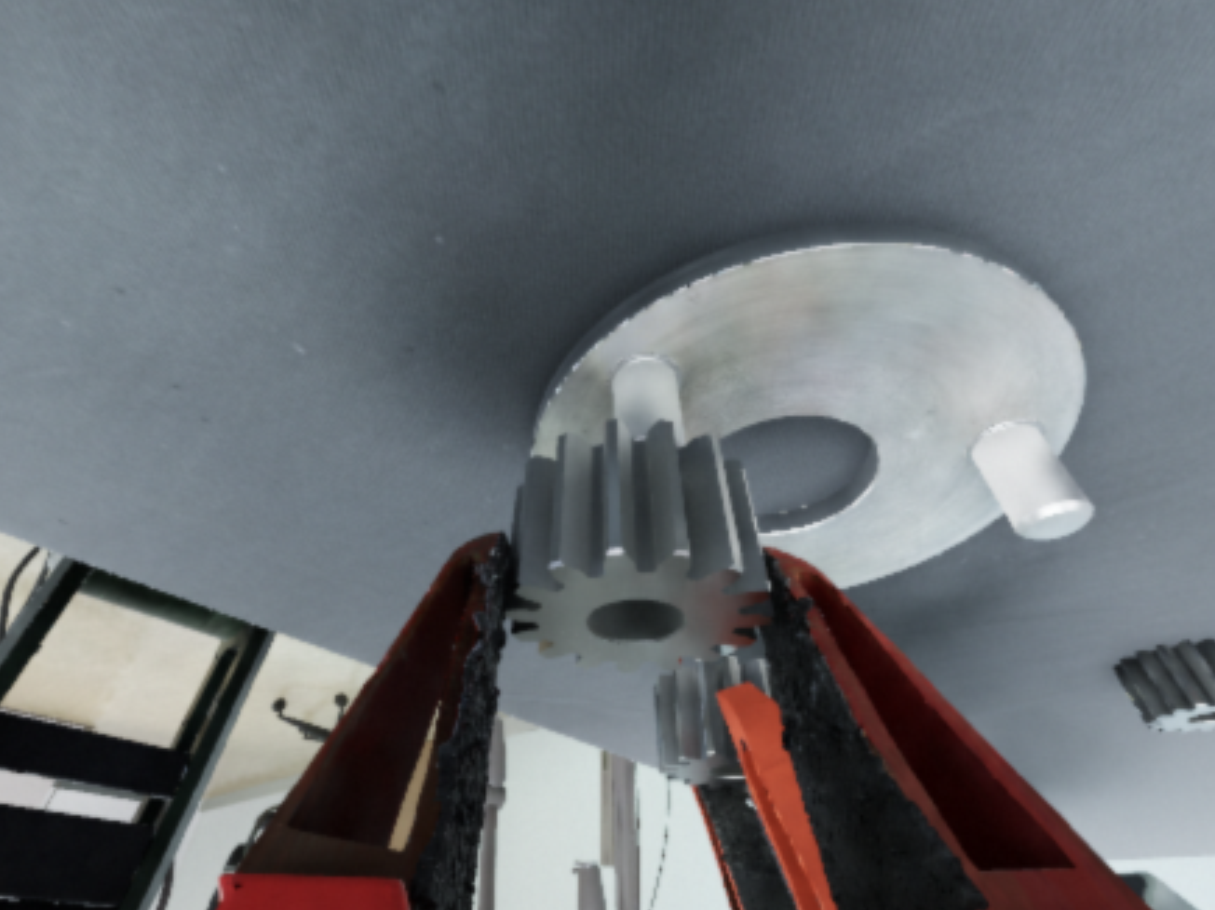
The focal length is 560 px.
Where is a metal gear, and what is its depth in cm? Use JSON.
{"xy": [627, 584], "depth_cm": 7.9}
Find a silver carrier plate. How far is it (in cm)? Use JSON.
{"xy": [995, 436], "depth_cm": 13.4}
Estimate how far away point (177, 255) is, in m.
0.116
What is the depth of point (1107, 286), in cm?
11.6
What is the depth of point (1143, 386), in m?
0.135
